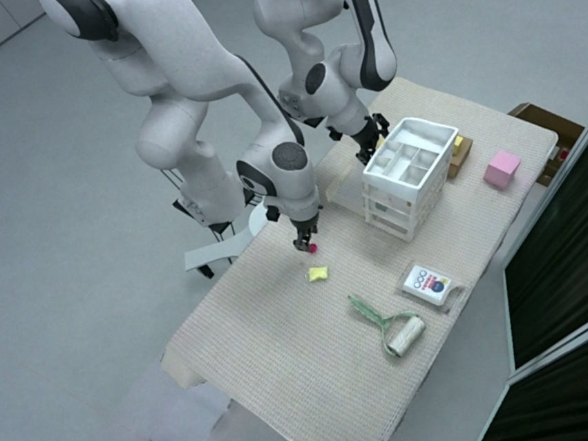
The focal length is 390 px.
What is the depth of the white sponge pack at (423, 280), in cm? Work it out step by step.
Real span ≈ 12.7 cm
Opposite edges: (404, 272), (448, 292)
Apparent span = √((448 − 404)² + (292 − 272)²) = 48 px
Distance = focal length × real span / apparent span = 390 × 12.7 / 48 = 103.2 cm
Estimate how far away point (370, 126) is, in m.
1.024
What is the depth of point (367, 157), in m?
1.082
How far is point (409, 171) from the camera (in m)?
0.953
